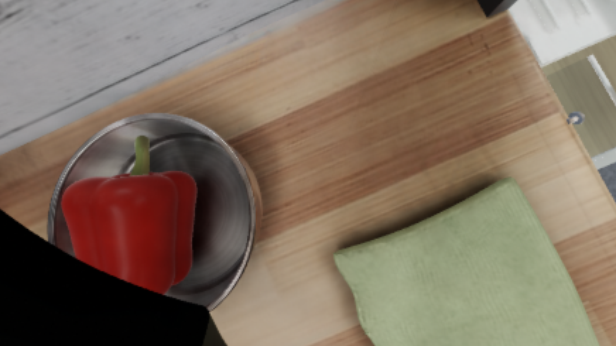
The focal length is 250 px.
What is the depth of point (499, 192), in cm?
12.0
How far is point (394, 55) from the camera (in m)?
0.14
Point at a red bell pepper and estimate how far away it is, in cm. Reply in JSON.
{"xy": [151, 239], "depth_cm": 10.1}
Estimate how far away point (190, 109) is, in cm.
14.6
